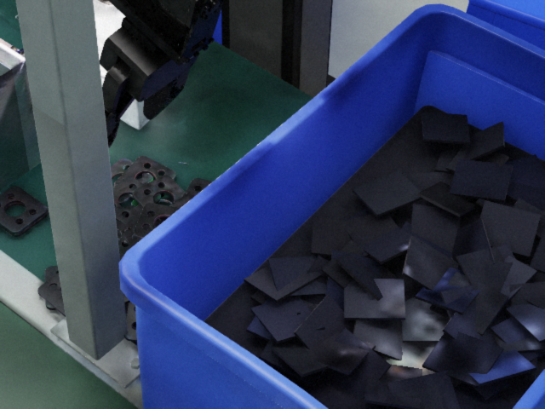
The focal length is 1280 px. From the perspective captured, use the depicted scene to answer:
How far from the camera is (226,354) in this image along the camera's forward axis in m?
1.067

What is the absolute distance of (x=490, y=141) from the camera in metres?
1.373

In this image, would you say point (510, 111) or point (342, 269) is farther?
point (510, 111)

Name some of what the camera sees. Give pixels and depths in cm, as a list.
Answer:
- dark grey face plate (117,188): 144.6 cm

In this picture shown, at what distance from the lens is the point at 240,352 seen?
3.493ft

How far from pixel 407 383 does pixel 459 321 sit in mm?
88

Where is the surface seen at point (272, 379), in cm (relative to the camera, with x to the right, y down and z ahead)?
(0.0, 14.3, 104.6)

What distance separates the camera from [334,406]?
1167mm

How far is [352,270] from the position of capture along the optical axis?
1.244 metres

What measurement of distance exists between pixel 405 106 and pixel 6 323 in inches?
19.87

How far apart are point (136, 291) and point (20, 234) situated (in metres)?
0.335

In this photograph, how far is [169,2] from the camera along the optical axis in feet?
3.634

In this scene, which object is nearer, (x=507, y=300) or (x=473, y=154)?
(x=507, y=300)

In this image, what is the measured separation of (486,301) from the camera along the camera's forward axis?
48.52 inches

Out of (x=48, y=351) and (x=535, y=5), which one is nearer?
(x=48, y=351)

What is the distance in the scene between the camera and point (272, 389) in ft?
3.437

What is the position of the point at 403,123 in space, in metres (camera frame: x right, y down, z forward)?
(0.151, -0.093, 1.477)

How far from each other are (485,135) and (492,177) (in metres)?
0.065
